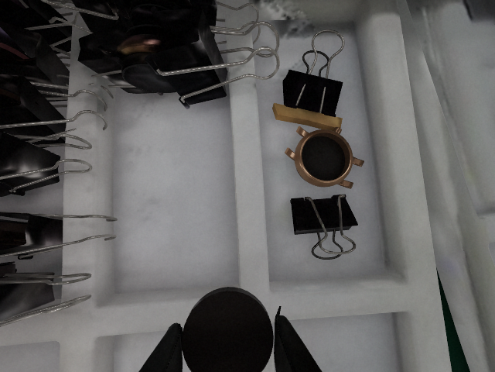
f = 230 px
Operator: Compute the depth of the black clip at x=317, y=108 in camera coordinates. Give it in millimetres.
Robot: approximately 177 mm
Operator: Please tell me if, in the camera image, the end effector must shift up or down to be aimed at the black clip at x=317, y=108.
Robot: up
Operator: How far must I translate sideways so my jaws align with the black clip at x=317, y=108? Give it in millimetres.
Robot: right 66 mm
